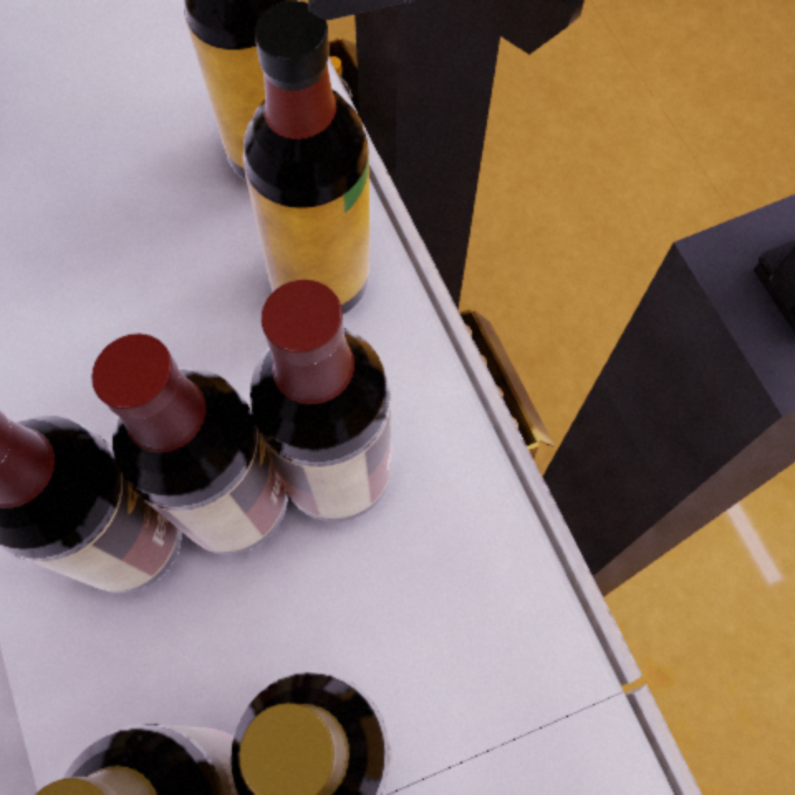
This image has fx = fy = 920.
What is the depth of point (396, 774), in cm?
53.1
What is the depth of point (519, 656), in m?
0.550
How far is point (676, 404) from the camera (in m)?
0.737
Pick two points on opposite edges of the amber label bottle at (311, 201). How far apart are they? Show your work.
Real size ≈ 6.8 cm
Opposite edges: (252, 201), (368, 201)
Size in the image = 368 - 252 = 116 px
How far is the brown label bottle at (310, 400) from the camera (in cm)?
44.7
